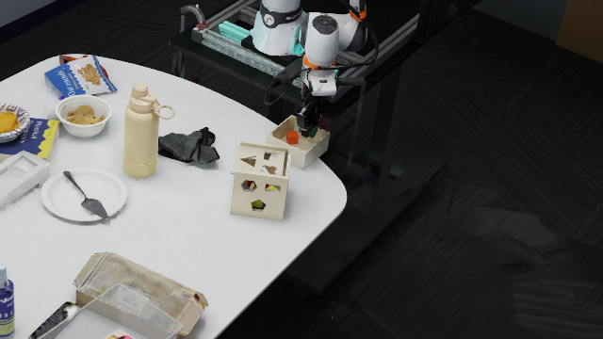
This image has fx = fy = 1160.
> Compute the depth of the blue snack bag located at (86, 70) in camera coordinates. [metres] Answer in a sentence.
From the lens, the blue snack bag located at (86, 70) is about 3.39 metres away.
> Who's farther from the camera here, pixel (13, 320) or the cream water bottle located at (137, 162)? Answer in a sentence.
Measured from the camera, the farther of pixel (13, 320) and the cream water bottle located at (137, 162) is the cream water bottle located at (137, 162).
> What's the camera depth reading for the wooden shape sorter located at (240, 199) (metres)? Answer in a sentence.
In camera coordinates, the wooden shape sorter located at (240, 199) has a depth of 2.98 metres.
